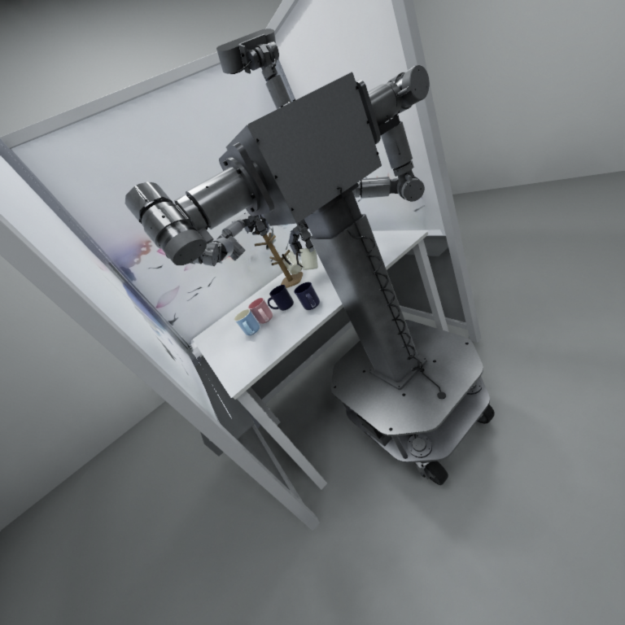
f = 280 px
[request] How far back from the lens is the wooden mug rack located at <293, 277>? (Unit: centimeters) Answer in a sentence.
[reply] The depth is 150.2cm.
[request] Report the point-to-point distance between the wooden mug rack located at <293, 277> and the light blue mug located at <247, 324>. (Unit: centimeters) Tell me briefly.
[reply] ~43.2cm
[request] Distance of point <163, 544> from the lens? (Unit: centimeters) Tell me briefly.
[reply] 145.4cm or so.
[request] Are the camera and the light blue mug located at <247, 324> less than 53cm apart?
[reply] no
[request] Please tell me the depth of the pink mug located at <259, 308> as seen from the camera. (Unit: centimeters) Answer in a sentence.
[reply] The camera is 120.8cm from the pink mug located at <259, 308>.
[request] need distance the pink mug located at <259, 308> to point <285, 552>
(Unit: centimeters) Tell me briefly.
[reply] Just about 104.2cm.
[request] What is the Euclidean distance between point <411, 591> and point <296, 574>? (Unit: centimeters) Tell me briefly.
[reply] About 44.3cm apart.
